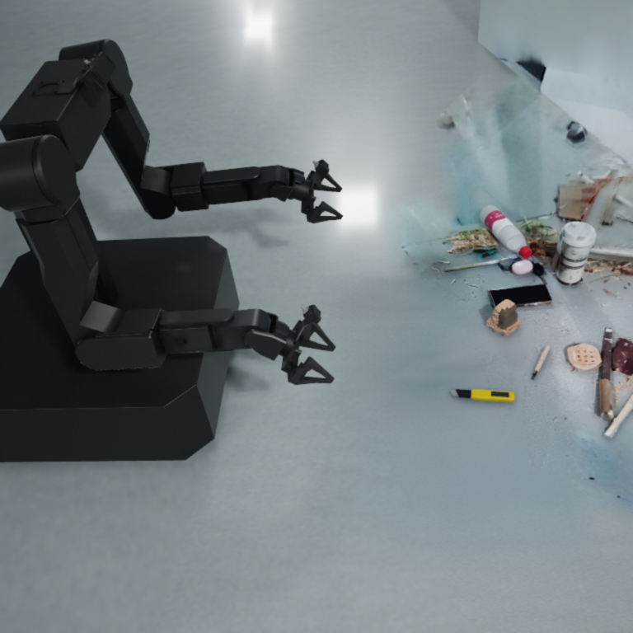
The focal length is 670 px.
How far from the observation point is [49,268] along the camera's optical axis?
49.07 inches

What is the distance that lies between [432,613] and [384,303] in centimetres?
90.9

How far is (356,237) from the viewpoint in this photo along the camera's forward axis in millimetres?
2239

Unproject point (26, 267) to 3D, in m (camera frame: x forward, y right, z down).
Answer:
(1.872, -0.806, -0.136)

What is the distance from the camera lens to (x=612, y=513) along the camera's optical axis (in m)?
1.472

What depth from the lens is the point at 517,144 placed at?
8.374 feet

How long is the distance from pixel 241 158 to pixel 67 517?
61.47 inches

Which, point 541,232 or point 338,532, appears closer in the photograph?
point 338,532

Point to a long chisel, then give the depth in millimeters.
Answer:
[603, 404], 1648 millimeters

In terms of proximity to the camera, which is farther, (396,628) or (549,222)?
(549,222)

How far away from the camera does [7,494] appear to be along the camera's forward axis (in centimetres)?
165.0

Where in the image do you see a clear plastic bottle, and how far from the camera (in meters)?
(499,219), 2.137 meters

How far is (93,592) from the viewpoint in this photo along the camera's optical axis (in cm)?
145.3

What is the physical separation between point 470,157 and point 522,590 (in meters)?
1.637

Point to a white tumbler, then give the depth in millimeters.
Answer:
(569,260), 1917 millimeters

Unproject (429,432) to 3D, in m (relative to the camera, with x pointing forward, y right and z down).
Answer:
(1.666, 0.280, 0.287)

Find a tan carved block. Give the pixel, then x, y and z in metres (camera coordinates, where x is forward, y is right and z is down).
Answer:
(506, 318), at (1.828, 0.516, 0.006)

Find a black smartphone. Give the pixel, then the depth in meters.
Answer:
[536, 296], 1.953 meters

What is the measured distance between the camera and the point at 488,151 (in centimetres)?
253.8

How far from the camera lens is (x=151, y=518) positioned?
1566 mm

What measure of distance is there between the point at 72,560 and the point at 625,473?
4.159 feet

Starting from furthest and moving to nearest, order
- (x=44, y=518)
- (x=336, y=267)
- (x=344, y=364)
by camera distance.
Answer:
(x=336, y=267) → (x=344, y=364) → (x=44, y=518)
